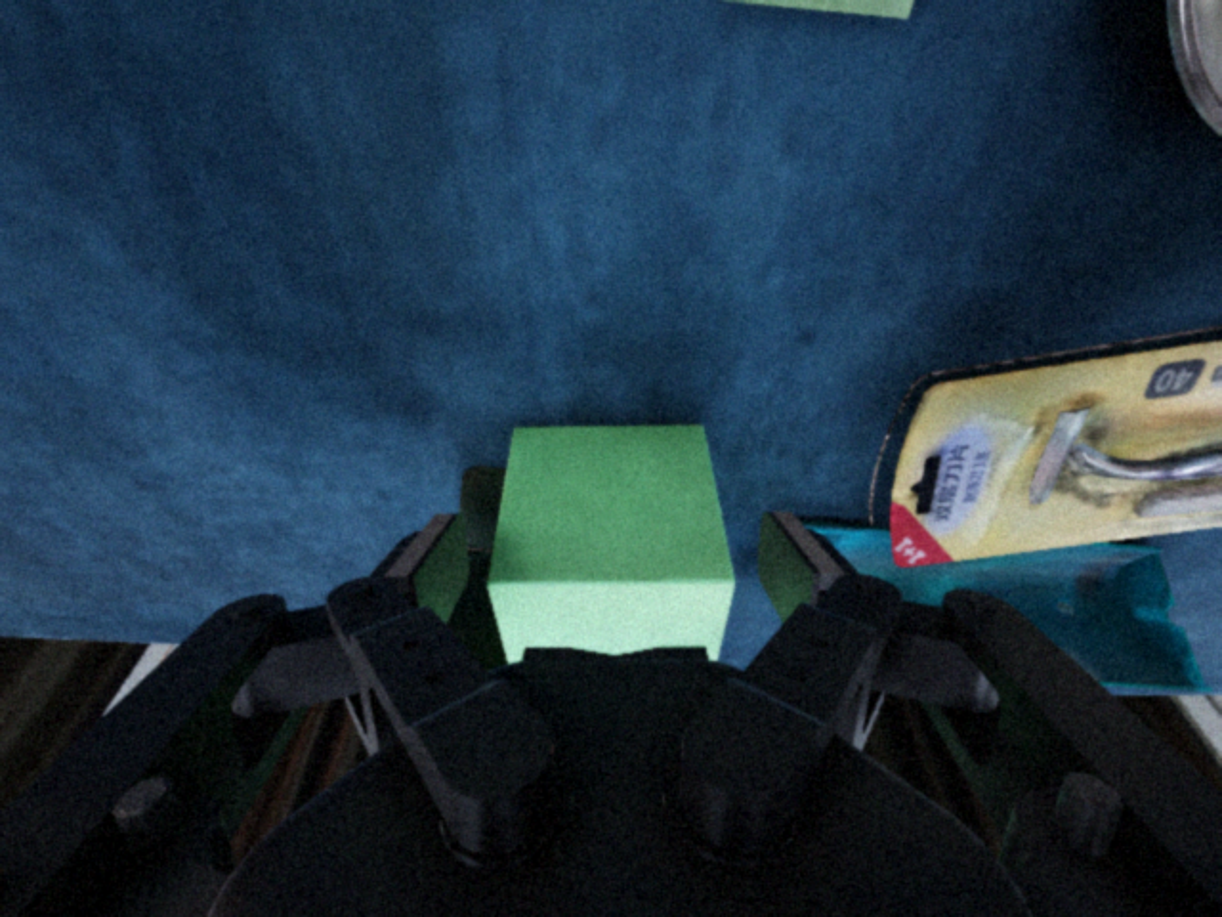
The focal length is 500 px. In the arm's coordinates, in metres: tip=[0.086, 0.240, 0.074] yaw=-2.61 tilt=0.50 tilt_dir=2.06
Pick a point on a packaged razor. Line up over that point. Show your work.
Packaged razor: pixel (1146, 447)
Spot straight below the gripper: (613, 497)
Gap right in the image ~ 0.187 m
Gap up in the image ~ 0.001 m
Image right, in the arm's axes = (cos(yaw), sin(yaw)) = (cos(-2.61), sin(-2.61)) = (-0.862, -0.507)
Image up, in the arm's axes = (-sin(yaw), cos(yaw)) = (0.507, -0.862)
Move = gap right * image right + gap up * image up = 0.187 * (-0.862, -0.507) + 0.001 * (0.507, -0.862) = (-0.161, -0.096) m
Target = tip + move = (0.086, 0.240) + (-0.161, -0.096) = (-0.075, 0.144) m
Distance to move = sqrt((-0.161)**2 + (-0.096)**2) = 0.187 m
Already lined up (within 0.02 m)? 0.187 >= 0.02, so no
